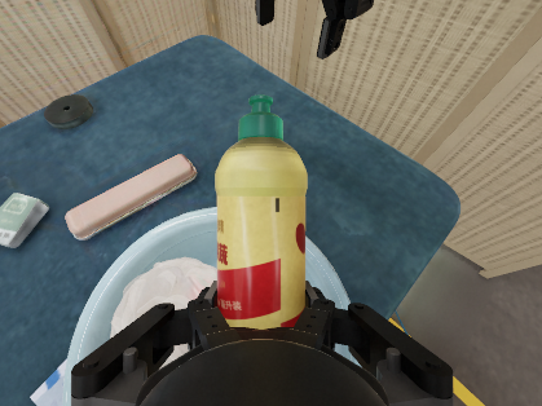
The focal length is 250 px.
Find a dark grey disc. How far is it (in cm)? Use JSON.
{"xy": [78, 107], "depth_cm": 48.6}
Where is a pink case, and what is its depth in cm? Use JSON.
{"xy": [180, 168], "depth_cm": 40.0}
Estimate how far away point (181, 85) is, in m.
0.55
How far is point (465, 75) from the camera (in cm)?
63.5
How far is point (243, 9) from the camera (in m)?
0.95
